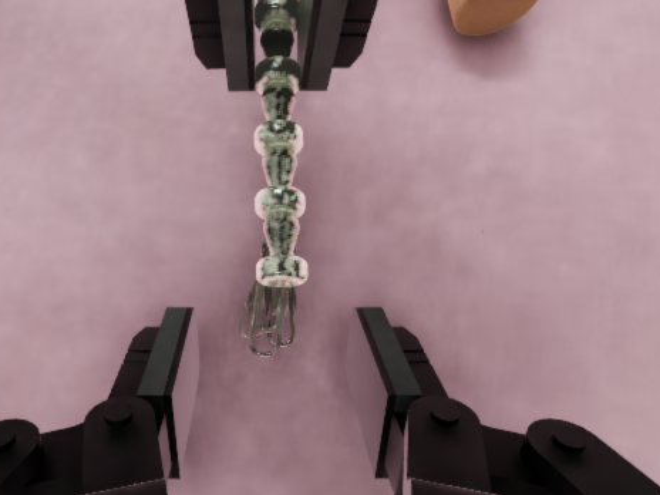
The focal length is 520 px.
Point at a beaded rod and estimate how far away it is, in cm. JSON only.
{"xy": [279, 141], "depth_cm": 11.8}
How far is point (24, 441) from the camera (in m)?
0.084
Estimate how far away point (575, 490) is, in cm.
7.7
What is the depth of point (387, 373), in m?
0.102
